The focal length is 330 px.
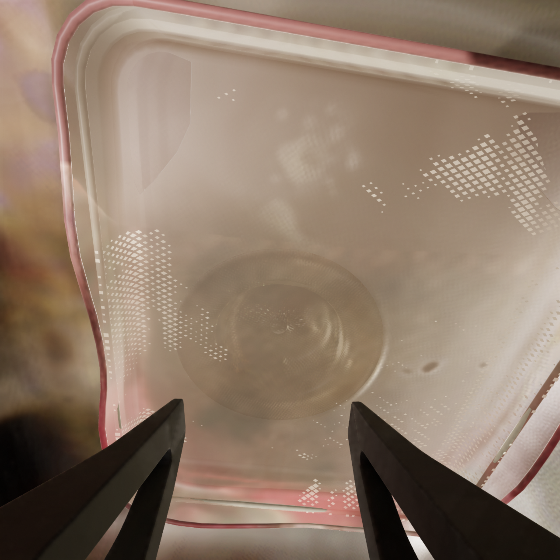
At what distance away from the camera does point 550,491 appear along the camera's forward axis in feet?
0.628

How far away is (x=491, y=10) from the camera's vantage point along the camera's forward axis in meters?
0.121

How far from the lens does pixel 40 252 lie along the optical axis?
6.50 inches

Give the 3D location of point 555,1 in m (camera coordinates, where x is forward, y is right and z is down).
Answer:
(0.117, 0.096, -0.097)

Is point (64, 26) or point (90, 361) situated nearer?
point (64, 26)

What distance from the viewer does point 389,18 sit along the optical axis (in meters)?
0.124

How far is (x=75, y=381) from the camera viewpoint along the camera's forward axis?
20.4 cm

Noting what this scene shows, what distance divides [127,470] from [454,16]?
0.175 meters

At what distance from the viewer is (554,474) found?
0.191 m

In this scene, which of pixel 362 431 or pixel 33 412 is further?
pixel 33 412

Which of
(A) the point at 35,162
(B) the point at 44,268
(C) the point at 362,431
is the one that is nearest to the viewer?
(C) the point at 362,431

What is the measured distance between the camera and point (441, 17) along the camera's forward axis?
0.123 meters

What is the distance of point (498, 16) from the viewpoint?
0.122 m

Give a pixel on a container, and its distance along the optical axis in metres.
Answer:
(278, 506), 0.224 metres

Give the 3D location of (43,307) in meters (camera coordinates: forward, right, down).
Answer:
(0.180, -0.127, 0.015)

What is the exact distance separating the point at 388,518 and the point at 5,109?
0.648 ft

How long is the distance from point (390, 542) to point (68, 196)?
0.141 metres

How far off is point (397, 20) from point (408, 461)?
146 millimetres
